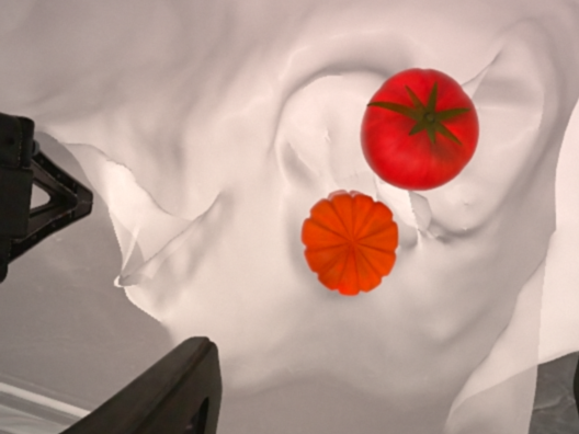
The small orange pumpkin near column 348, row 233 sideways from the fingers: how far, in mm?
Left by 11 mm
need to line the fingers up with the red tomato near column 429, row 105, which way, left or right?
Right
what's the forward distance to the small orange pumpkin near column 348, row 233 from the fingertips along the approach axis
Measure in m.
0.199 m
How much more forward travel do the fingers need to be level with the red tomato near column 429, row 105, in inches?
9.1 in
